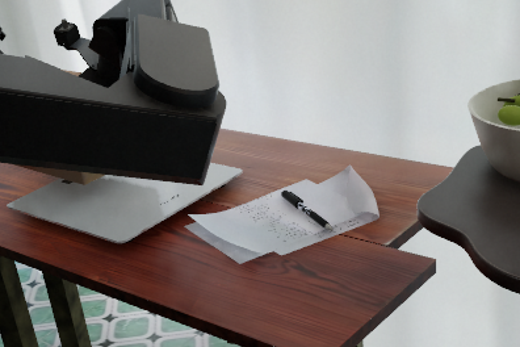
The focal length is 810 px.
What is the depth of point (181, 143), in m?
0.746
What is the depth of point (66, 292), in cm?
167.4
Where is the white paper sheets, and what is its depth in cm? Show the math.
Position in the image: (340, 193)
Edge pixels: (208, 243), (372, 193)
Size in pixels = sqrt((372 - 208)**2 + (243 - 193)**2) = 171 px
Physical size ~ 24.0 cm
Depth = focal length * physical size / size in pixels = 810 * 24.0 / 171 = 113.7 cm
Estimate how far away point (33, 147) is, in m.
0.719
